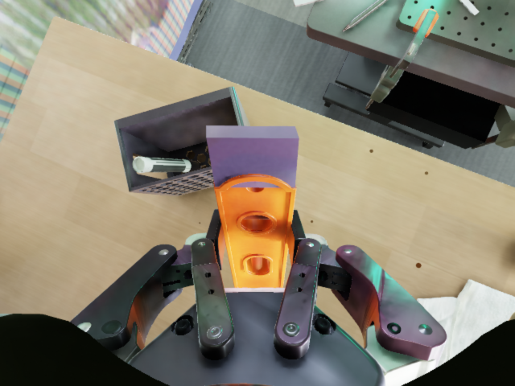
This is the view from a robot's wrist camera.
1. From this vantage point, how far off is the pen in mm?
438 millimeters
2. From the wrist camera view, how far is the marker at [154, 166] from the fingertips in mm?
177 millimeters
3. Is the pen sitting left or right of the fingertips?
Right
4. In the tool frame, where vertically is the pen compared with the gripper's line of pointing in mm?
Up by 172 millimeters
